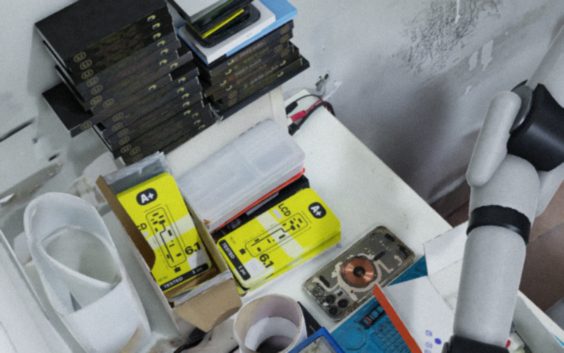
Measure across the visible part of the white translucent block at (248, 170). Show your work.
Actual size: about 19.1 cm
Edge pixels: (191, 208), (294, 140)
Apparent size = sqrt((294 - 191)^2 + (208 - 140)^2) = 123 px
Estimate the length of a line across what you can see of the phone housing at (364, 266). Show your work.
Actual size: about 16.1 cm
Edge pixels: (317, 304), (399, 239)
Apparent size = sqrt((399 - 317)^2 + (304 - 239)^2) = 105 px
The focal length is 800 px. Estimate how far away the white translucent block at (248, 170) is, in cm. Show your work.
Distance = focal length * actual size / apparent size = 800 * 19.1 / 123 = 124.2 cm
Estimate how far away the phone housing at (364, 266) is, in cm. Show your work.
Distance = focal length * actual size / apparent size = 800 * 16.1 / 105 = 122.7 cm
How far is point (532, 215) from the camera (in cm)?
83.7
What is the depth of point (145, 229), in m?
1.14
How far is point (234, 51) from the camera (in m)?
1.10
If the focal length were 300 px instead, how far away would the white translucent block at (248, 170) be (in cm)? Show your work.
Distance = focal length * actual size / apparent size = 300 * 19.1 / 123 = 46.6 cm
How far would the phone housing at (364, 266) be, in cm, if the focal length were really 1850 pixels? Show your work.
Distance = focal length * actual size / apparent size = 1850 * 16.1 / 105 = 283.7 cm
